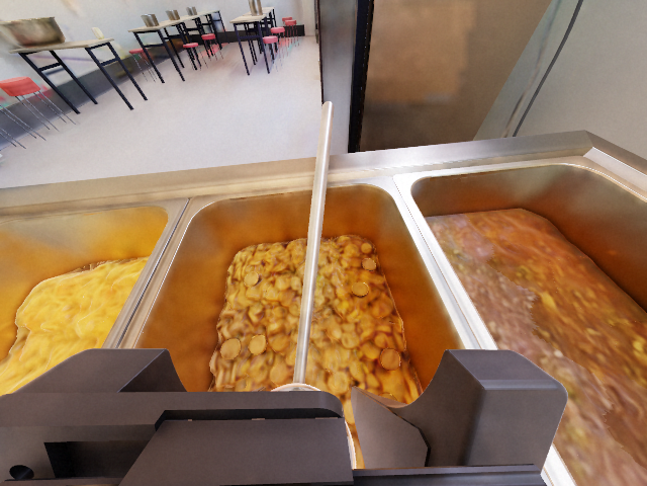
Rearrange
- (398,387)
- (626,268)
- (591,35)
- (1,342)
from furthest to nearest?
(591,35)
(1,342)
(626,268)
(398,387)

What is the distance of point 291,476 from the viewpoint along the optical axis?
0.081 feet

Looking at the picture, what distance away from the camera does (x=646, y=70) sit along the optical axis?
1.445 feet

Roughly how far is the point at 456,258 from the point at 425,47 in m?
0.546

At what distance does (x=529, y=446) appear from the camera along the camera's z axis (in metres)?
0.042

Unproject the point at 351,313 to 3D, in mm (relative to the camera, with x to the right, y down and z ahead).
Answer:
(42, 107, 290)

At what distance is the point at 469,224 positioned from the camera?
14.42 inches

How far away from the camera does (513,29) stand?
1.545 feet

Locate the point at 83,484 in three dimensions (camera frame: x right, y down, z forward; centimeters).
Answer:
(-3.4, 3.4, 2.7)

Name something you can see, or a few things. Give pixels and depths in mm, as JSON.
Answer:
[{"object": "steel tray", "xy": [619, 244], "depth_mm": 281}, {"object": "red brown stew", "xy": [592, 346], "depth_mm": 240}, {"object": "large metal ladle", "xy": [318, 176], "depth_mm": 286}]

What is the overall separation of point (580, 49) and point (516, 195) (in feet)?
2.024

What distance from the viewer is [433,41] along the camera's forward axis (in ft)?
1.554

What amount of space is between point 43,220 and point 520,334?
0.728 metres

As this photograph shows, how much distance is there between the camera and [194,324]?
0.851 ft

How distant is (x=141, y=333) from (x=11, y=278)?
362 mm

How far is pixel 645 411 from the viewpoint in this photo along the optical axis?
0.671 feet

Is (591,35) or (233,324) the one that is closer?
(233,324)

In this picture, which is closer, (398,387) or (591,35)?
(398,387)
